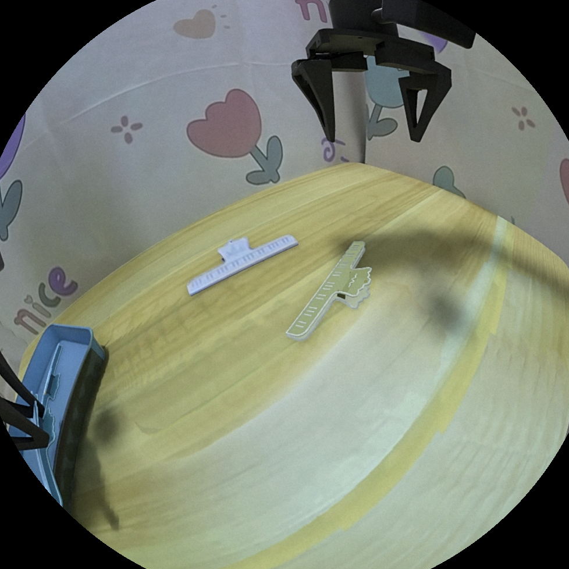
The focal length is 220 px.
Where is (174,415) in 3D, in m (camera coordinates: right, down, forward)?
(-0.091, 0.107, 0.141)

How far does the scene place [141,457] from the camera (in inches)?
4.40

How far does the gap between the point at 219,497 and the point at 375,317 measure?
193 millimetres

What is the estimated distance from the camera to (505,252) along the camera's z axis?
0.203 m

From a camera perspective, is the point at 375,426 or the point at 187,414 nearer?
the point at 375,426

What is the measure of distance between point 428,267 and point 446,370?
12.4cm

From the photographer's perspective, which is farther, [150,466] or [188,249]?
[188,249]

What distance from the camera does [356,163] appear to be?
50.8cm

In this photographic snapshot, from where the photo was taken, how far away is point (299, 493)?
0.307 ft

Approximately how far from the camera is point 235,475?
10.6 centimetres

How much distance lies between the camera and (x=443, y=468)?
0.081 m

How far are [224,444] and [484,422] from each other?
198 mm

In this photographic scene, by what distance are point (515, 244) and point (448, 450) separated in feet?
1.143

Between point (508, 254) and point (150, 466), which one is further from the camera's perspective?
point (508, 254)

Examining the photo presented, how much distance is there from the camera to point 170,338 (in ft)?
0.649

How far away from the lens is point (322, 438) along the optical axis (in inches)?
4.69

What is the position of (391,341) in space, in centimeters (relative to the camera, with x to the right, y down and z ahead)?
(8.8, 4.7, 16.1)
